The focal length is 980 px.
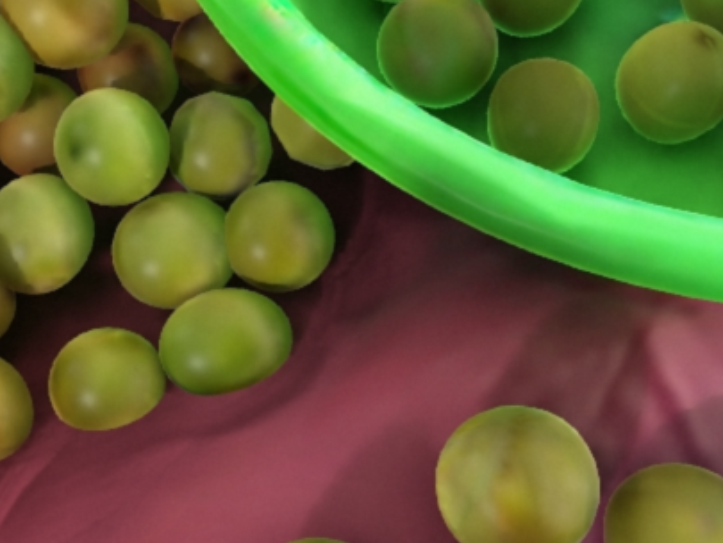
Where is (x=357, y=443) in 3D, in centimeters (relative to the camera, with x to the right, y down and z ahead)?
(-0.1, 4.3, 24.2)

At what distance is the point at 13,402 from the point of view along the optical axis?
256mm

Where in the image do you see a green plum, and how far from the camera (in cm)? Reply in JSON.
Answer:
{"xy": [452, 50], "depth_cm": 25.2}

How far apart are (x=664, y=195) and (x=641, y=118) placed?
0.03 meters

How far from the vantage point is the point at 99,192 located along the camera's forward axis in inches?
10.50

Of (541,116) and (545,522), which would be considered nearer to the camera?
(545,522)

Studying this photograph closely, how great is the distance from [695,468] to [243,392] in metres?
0.12

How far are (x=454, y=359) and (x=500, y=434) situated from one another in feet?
0.17

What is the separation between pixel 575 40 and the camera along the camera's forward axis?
0.29 meters

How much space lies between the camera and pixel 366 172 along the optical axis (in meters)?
0.31

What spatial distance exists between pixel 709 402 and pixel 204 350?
0.13 metres

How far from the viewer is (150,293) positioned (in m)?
0.28

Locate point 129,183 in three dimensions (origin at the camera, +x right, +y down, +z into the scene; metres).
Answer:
(-0.064, -0.024, 0.266)

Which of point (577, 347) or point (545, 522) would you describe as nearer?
point (545, 522)

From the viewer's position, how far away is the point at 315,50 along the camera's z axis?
180 mm

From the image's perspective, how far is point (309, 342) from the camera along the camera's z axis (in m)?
0.28

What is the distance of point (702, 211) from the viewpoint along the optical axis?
0.27m

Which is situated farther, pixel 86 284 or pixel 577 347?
pixel 86 284
